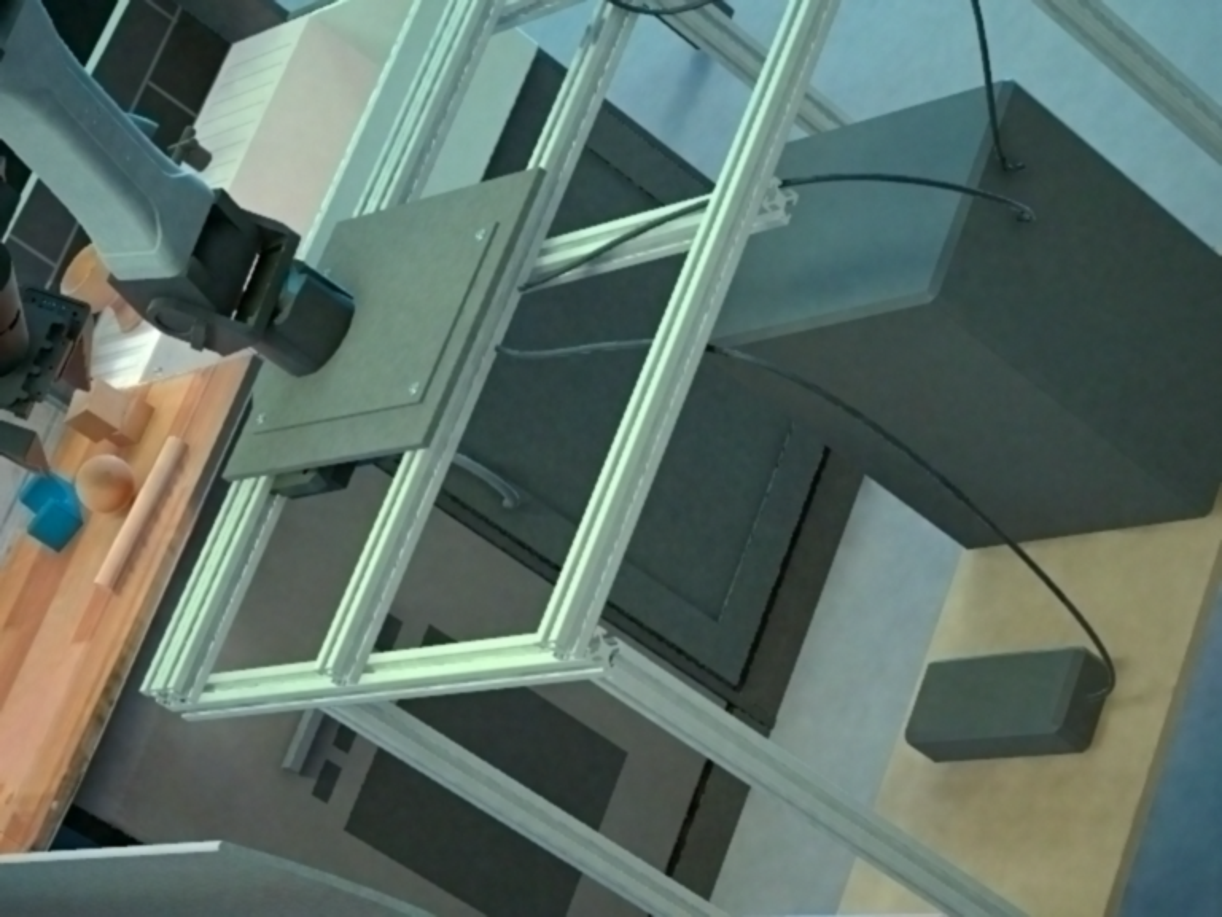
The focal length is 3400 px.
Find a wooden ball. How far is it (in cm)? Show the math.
Location: (112, 489)
Edges: (76, 484), (135, 484)
Size in the image = 135 - 76 = 59 px
Actual size ~ 4.1 cm
Distance = focal length * actual size / size in the image = 3400 * 4.1 / 59 = 236.3 cm
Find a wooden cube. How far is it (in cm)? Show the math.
Location: (107, 401)
Edges: (81, 433), (112, 387)
Size in the image = sqrt((112 - 81)**2 + (433 - 387)**2) = 55 px
Actual size ~ 4.0 cm
Distance = focal length * actual size / size in the image = 3400 * 4.0 / 55 = 247.3 cm
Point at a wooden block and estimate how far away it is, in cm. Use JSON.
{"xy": [132, 421], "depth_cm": 242.1}
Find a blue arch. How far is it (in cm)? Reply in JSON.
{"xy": [58, 515], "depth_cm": 241.1}
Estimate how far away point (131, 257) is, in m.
2.026
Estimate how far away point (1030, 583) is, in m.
2.187
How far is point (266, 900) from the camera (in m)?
1.731
